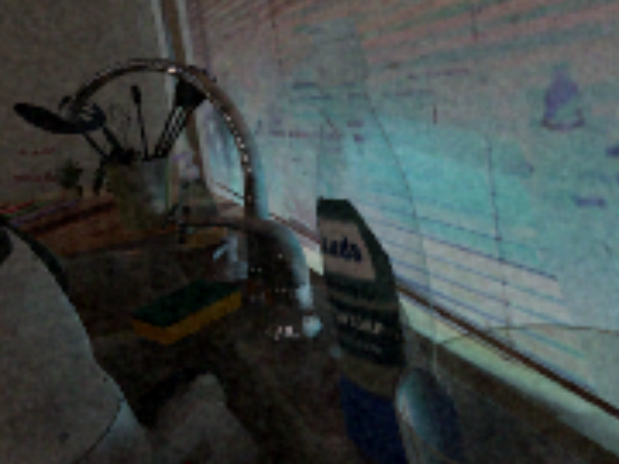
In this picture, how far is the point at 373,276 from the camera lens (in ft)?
1.120

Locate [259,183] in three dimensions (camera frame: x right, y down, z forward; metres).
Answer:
(-0.056, -0.053, 0.633)

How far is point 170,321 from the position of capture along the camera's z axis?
0.582 metres

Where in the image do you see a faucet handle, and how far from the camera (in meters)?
(280,269), 0.544 meters

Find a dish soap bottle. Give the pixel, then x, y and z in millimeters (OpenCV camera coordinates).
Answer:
[383,345], at (37, 59, 352)

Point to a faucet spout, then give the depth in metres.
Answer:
(225, 101), 0.624 metres

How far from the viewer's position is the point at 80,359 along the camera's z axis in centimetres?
35.0

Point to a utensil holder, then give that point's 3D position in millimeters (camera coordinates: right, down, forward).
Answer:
(139,204), at (-316, -54, 1096)

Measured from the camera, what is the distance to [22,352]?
12.51 inches

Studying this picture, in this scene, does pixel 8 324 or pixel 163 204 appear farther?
pixel 163 204

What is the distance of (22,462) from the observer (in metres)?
0.334

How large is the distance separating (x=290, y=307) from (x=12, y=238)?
0.271 m

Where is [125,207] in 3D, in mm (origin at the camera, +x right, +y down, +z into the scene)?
(-344, -48, 1102)

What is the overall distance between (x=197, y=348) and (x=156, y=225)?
0.550 metres

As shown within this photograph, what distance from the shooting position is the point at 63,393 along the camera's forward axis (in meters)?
0.338

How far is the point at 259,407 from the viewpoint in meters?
0.517

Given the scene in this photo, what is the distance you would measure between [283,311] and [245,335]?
5.6 cm

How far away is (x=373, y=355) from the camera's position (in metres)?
0.359
